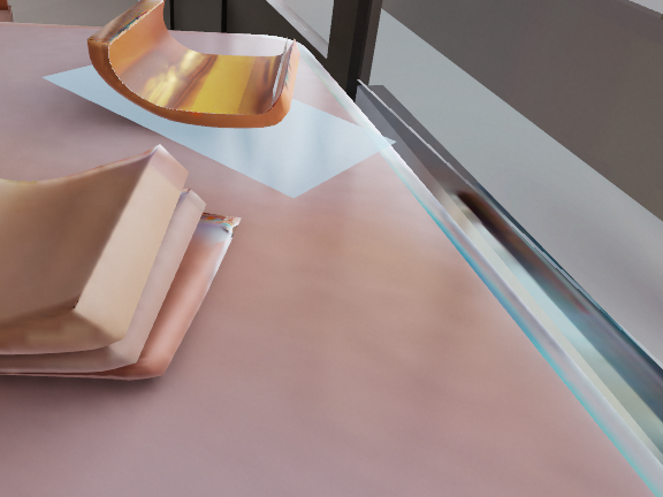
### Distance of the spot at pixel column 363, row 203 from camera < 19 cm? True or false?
false

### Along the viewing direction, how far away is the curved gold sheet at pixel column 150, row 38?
about 39.4 cm

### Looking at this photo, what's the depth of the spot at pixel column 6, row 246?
about 23.3 cm

